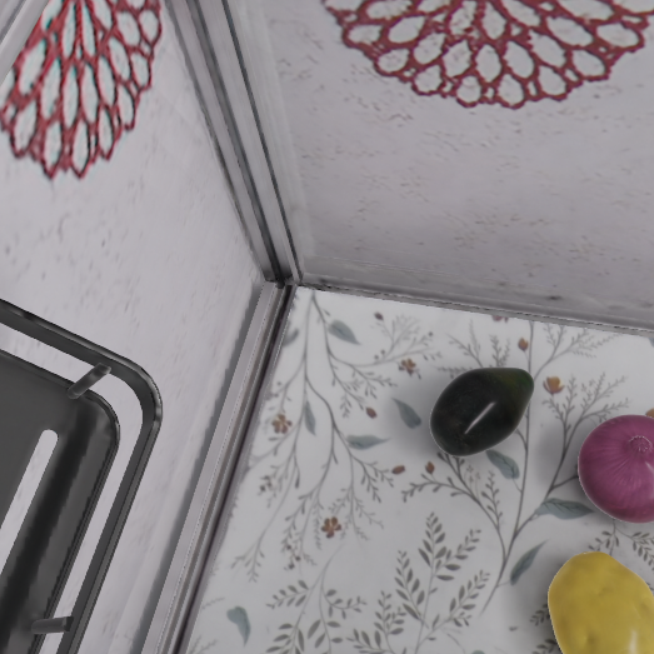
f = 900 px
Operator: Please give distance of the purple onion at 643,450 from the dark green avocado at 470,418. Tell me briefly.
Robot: It's about 116 millimetres.
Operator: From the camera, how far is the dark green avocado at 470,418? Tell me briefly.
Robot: Roughly 626 millimetres from the viewpoint.
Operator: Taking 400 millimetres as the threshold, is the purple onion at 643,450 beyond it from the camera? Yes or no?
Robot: yes
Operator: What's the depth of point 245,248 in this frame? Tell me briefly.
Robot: Close to 774 millimetres.
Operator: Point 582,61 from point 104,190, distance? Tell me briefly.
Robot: About 306 millimetres, straight-line.
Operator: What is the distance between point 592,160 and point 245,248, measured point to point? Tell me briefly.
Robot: I get 295 millimetres.
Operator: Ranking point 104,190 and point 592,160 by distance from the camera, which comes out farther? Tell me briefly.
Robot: Point 592,160 is farther.
